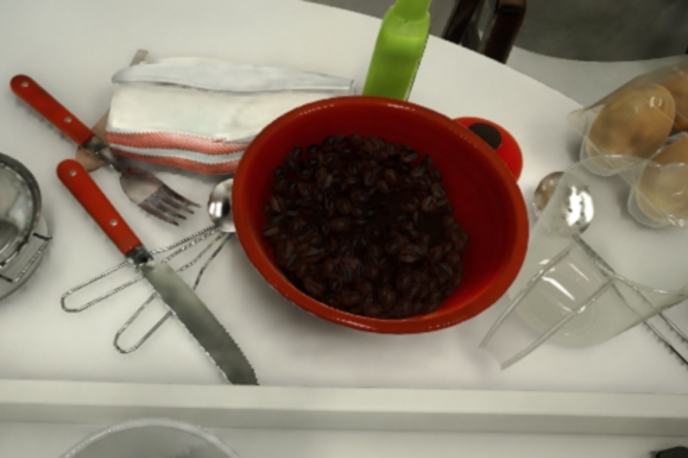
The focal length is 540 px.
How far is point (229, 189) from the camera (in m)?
0.349
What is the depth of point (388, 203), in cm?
34.5
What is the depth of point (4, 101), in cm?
40.7
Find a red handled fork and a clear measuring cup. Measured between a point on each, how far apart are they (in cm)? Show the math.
Red handled fork: at (25, 88), depth ≈ 39.3 cm
Clear measuring cup: at (589, 252), depth ≈ 33.4 cm
Difference across the image ≈ 39.1 cm
Depth difference = 39.3 − 33.4 = 5.9 cm
Straight-line distance = √(difference across the image² + depth difference²) = √(39.1² + 5.9²) = 39.5 cm
